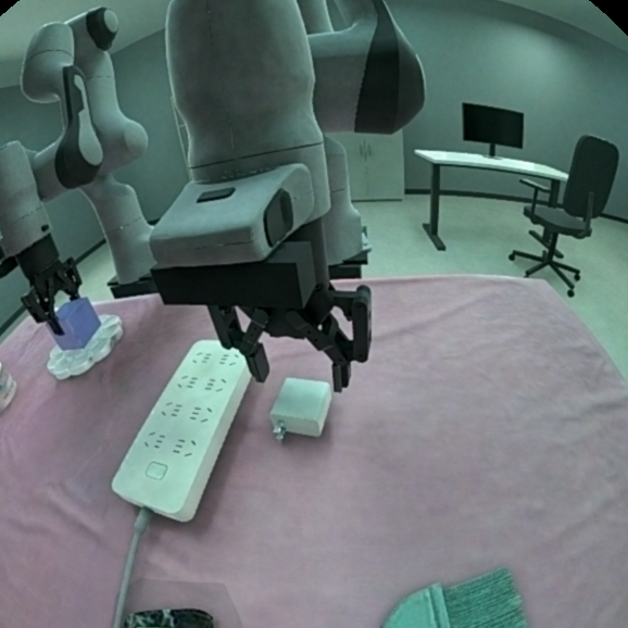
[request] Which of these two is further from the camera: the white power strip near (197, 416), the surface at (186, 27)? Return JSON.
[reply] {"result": "white power strip near (197, 416)"}
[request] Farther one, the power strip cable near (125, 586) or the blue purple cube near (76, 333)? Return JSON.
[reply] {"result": "blue purple cube"}
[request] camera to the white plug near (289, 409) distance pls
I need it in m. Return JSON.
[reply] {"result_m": 0.291}
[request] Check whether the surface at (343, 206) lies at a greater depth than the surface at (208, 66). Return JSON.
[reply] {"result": true}
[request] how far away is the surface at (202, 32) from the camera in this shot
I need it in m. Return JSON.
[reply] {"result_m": 0.107}
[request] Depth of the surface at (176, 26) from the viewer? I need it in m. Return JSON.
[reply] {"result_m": 0.107}
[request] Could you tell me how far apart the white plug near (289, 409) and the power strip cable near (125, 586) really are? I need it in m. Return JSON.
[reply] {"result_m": 0.235}
